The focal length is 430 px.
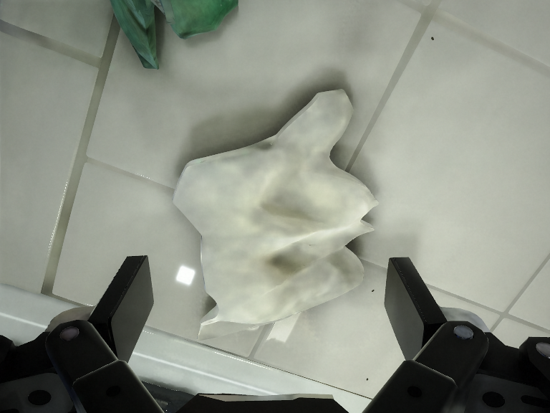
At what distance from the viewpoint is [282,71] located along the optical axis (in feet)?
0.587

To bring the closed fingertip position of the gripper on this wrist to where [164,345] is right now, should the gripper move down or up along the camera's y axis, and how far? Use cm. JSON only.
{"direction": "down", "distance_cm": 5.6}

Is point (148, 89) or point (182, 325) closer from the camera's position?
point (148, 89)

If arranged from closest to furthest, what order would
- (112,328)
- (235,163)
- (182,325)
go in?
1. (112,328)
2. (235,163)
3. (182,325)

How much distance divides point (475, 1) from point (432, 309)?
0.400 ft

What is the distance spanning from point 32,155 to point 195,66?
85mm

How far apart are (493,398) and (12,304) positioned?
0.735 feet

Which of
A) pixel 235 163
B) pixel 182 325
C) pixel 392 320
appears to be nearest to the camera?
pixel 392 320

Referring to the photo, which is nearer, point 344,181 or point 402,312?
point 402,312

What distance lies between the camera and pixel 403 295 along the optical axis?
0.136 metres

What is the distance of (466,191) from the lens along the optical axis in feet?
0.656

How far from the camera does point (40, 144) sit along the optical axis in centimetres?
19.2

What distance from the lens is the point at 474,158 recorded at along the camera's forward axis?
0.635 feet

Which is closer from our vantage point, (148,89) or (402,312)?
(402,312)

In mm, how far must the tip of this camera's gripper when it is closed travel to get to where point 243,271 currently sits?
25

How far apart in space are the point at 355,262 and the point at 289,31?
10.5 cm

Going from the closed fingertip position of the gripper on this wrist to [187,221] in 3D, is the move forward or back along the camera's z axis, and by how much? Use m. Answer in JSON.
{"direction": "forward", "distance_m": 0.038}

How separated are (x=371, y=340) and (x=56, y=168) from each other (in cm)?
18.0

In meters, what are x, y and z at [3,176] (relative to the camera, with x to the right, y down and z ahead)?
(-0.123, -0.014, 0.196)

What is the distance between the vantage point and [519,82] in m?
0.180

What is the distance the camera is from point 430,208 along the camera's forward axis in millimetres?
203

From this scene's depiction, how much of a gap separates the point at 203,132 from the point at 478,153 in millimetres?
122

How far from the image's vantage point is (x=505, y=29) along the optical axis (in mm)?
172

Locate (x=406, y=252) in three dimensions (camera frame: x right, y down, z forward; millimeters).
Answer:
(64, 23, 213)

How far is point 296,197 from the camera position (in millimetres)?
187

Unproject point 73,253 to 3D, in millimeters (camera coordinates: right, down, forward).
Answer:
(-99, 23, 214)

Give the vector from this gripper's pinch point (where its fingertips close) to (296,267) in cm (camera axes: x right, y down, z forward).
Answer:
(1.2, 0.7, 3.0)
